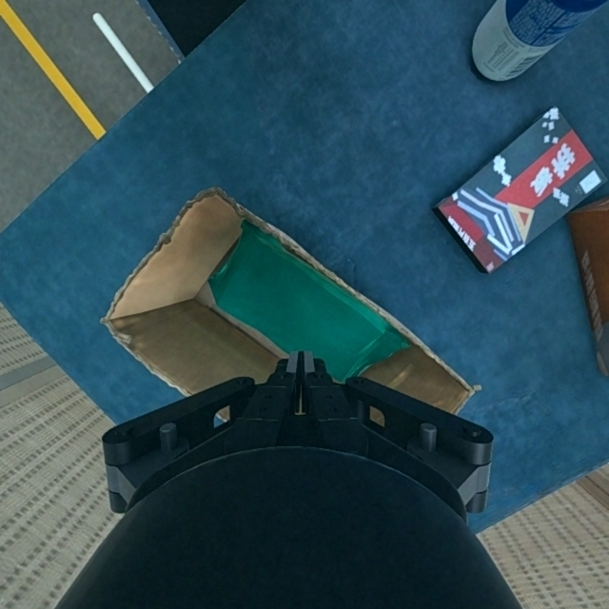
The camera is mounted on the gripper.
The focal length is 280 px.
Q: How far away does the spot at (583, 382) sit from the point where this was shot?
A: About 13.8in
Q: Please compute the straight-line distance between the spot at (184, 27) and the spot at (583, 382).
A: About 29.1in
Q: Is the spot at (184, 27) more than 30in from where the picture was taken? Answer yes or no.
A: No
Q: camera to the spot at (428, 323) longer than camera to the spot at (513, 583)? Answer yes or no.
A: No
Q: Find the distance between the spot at (544, 264) and the camera.
A: About 12.8in
Q: How long would a straight line from the spot at (544, 264) to the spot at (513, 583) be?
A: About 28.2in
